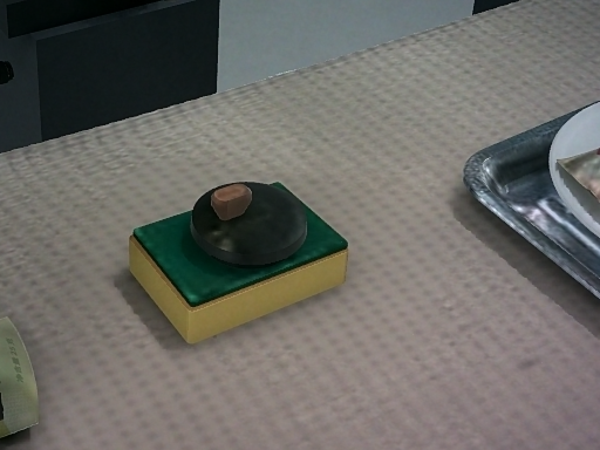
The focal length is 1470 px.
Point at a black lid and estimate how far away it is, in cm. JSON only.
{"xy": [274, 229], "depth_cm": 76.1}
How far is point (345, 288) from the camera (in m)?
0.797
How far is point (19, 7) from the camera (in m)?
0.963
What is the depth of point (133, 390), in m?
0.728
